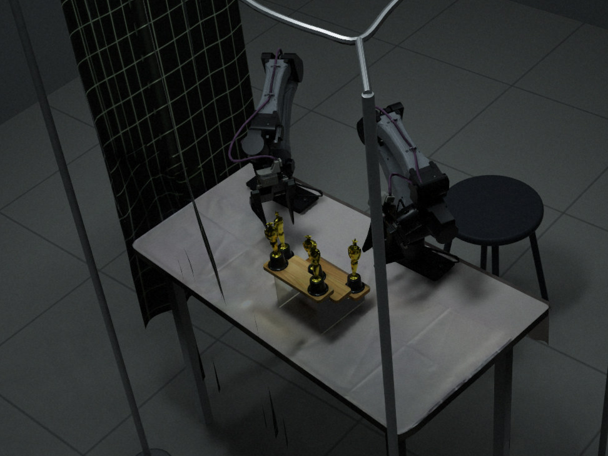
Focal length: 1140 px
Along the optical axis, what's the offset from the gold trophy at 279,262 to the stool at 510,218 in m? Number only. 0.71
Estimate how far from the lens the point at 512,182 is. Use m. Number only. 3.56
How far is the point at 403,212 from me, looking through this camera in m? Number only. 2.68
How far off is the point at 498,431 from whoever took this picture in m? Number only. 3.05
